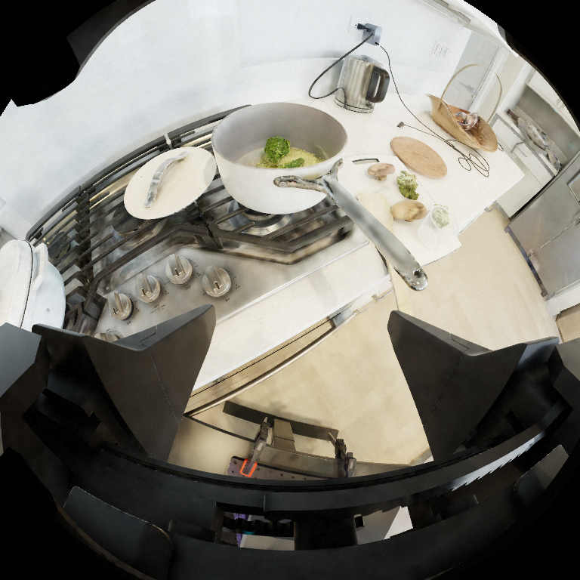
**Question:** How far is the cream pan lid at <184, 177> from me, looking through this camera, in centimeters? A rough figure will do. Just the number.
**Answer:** 37

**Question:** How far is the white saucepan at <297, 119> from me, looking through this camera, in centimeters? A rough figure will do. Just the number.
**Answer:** 34

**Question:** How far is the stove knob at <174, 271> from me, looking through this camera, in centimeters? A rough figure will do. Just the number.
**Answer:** 31

